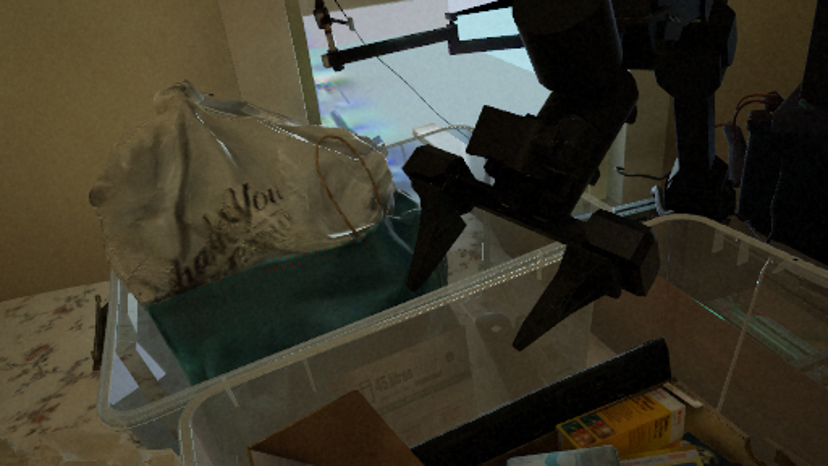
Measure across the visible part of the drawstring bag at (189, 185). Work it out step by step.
Physical span ~ 28.6 cm
Edge pixels: (98, 218), (349, 130)
Span in the image = sqrt((349 - 98)**2 + (218 - 130)**2) = 266 px
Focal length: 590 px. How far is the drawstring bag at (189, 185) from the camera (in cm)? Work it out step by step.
Depth = focal length * physical span / span in the image = 590 * 28.6 / 266 = 63.4 cm
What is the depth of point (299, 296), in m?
0.607
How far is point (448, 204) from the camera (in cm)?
43.0
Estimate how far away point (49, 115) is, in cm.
126.1
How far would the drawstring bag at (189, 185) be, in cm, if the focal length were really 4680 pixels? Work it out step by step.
Depth = focal length * physical span / span in the image = 4680 * 28.6 / 266 = 503.2 cm
